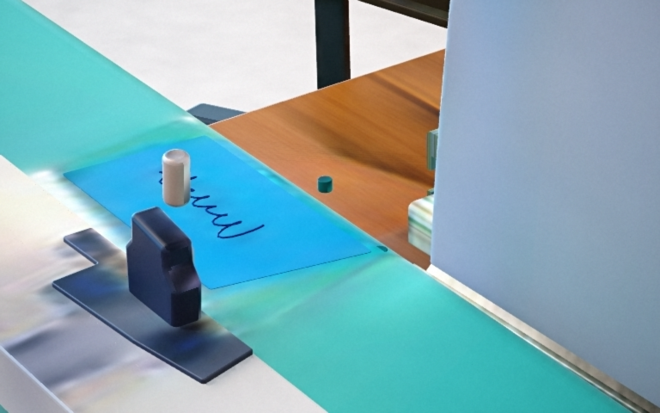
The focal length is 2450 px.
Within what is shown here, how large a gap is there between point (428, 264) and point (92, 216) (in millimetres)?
126

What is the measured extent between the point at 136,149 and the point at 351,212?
94 millimetres

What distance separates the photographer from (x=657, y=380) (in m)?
0.676

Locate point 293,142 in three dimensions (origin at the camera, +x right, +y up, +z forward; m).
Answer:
(-0.014, 0.024, 0.923)

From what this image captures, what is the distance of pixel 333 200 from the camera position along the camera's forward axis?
0.880 m

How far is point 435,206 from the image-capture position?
0.745m

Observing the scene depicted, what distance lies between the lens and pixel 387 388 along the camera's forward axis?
2.227 ft

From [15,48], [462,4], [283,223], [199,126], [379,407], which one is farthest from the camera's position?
[15,48]

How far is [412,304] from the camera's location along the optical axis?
72.0cm

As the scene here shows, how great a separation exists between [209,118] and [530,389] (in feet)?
1.295

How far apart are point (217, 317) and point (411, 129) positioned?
23.1cm

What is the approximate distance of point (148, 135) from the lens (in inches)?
32.49

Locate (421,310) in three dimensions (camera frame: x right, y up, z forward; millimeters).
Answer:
(27, -30, 717)

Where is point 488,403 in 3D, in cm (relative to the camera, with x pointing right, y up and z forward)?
(4.3, -5.4, 67.0)

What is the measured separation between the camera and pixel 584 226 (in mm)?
687

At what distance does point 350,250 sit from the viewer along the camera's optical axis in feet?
2.459

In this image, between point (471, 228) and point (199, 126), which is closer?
point (471, 228)

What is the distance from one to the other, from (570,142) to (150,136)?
0.620 ft

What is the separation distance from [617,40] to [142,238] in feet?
0.493

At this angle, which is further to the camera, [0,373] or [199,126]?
[199,126]

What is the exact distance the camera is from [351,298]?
2.375 feet

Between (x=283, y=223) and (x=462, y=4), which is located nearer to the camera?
(x=462, y=4)

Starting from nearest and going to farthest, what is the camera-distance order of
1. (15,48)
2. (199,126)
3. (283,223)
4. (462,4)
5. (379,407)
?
(379,407), (462,4), (283,223), (199,126), (15,48)
